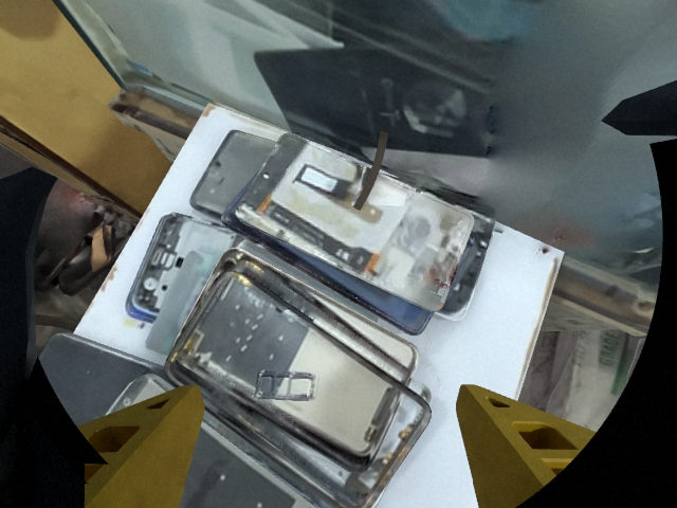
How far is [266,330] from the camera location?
18.7cm

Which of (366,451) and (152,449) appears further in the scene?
(366,451)

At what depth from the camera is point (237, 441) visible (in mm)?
172

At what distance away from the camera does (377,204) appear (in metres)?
0.192

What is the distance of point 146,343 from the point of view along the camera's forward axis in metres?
0.190

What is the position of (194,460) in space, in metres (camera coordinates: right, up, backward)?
(-0.088, -0.127, -0.172)

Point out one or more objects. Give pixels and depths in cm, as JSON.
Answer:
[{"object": "blue phone", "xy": [402, 318], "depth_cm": 18.2}]

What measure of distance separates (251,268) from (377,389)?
11.6 centimetres

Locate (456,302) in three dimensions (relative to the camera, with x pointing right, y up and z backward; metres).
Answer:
(0.081, -0.033, -0.192)

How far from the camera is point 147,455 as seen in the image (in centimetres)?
7.1

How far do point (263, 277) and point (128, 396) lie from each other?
0.109 meters

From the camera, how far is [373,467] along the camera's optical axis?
178mm

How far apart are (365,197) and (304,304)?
0.271 ft

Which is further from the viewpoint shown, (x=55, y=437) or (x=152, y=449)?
(x=152, y=449)

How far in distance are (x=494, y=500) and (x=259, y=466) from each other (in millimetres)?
147

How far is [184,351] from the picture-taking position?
0.185 m

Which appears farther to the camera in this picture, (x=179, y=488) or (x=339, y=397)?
(x=339, y=397)

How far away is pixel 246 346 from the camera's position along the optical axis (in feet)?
0.608
